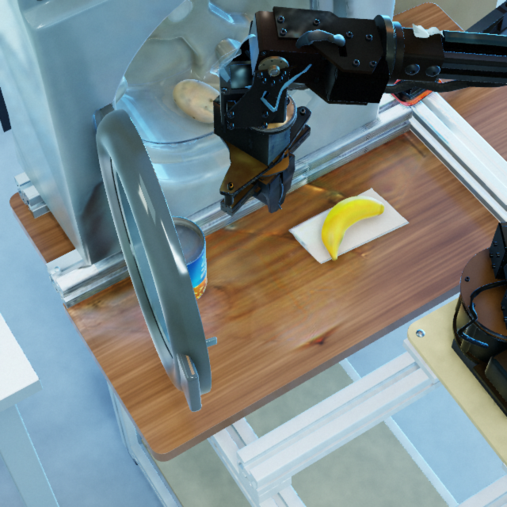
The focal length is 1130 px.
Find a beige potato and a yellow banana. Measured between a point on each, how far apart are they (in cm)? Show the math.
Beige potato: at (190, 91), depth: about 119.2 cm
Yellow banana: at (335, 223), depth: about 122.5 cm
Gap across the image: about 20.8 cm
Depth gap = 122.5 - 119.2 = 3.3 cm
Straight-line distance = sqrt(gap across the image^2 + depth gap^2) = sqrt(20.8^2 + 3.3^2) = 21.1 cm
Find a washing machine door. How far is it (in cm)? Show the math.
Position in the image: (158, 253)
Edge pixels: (103, 118), (204, 393)
Apparent span = sqrt((204 - 103)^2 + (393 - 118)^2) = 293 px
Physical span: about 24.1 cm
Depth = focal length * physical span / apparent span = 1130 * 24.1 / 293 = 92.9 cm
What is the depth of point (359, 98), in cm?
74.1
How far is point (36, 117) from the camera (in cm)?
105.0
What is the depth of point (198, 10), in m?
1.164
